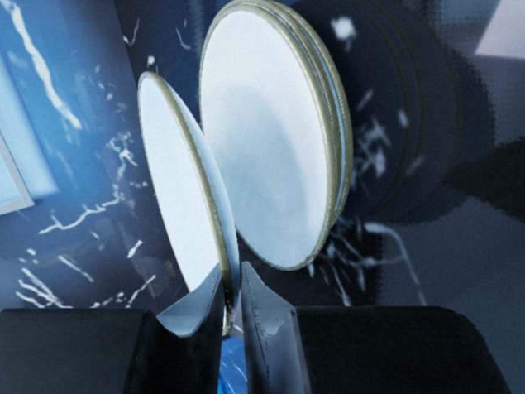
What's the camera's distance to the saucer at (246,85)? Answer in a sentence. From the lens, the saucer at (246,85) is about 19.2 cm away.
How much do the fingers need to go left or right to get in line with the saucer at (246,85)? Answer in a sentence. The left/right displacement of the saucer at (246,85) relative to the tool tip is 0.8 cm right.
